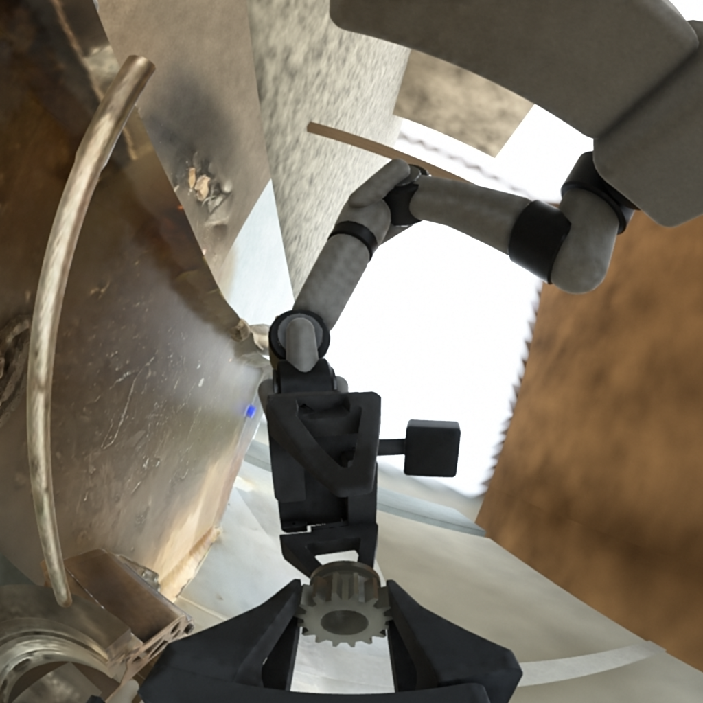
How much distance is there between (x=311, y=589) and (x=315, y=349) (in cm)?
23.1

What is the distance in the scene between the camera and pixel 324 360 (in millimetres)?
315

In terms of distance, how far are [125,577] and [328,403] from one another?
0.523ft

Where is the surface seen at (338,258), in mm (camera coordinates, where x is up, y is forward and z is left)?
(107, 383, 15)

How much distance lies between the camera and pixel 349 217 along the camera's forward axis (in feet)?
1.35

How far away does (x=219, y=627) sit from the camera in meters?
0.06

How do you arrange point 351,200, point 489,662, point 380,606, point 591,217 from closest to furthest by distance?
1. point 489,662
2. point 380,606
3. point 591,217
4. point 351,200

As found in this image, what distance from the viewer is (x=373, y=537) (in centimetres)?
20.0

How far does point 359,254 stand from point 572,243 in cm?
24.5

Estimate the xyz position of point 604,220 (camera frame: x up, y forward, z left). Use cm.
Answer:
(14.2, 28.3, -27.5)

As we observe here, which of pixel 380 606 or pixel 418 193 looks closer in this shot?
pixel 380 606

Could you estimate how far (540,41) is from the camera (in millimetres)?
156

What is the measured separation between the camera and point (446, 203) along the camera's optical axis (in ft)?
1.32

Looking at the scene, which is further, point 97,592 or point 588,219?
point 588,219

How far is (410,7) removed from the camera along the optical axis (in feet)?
0.56

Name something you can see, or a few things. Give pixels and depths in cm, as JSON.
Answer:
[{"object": "small grey gear", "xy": [322, 605], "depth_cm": 9.8}]

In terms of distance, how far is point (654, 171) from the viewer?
0.18 m

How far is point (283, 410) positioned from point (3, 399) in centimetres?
16.1
